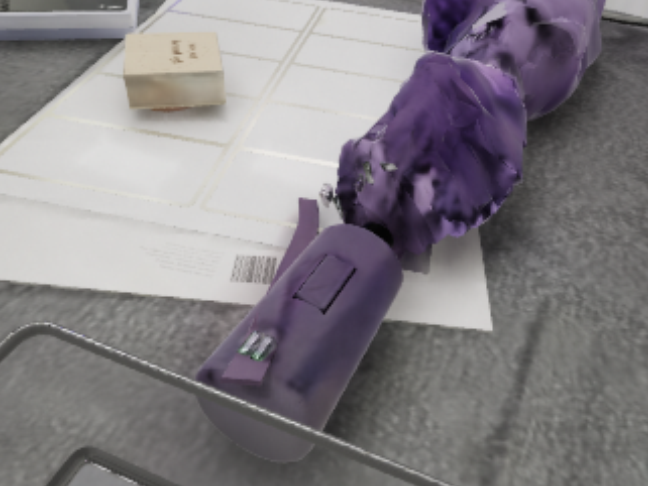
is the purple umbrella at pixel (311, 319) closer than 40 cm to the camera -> yes
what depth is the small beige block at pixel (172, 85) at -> 30.5 cm
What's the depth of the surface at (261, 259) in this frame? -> 24.2 cm
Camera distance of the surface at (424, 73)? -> 24.5 cm
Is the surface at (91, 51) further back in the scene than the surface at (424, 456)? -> yes
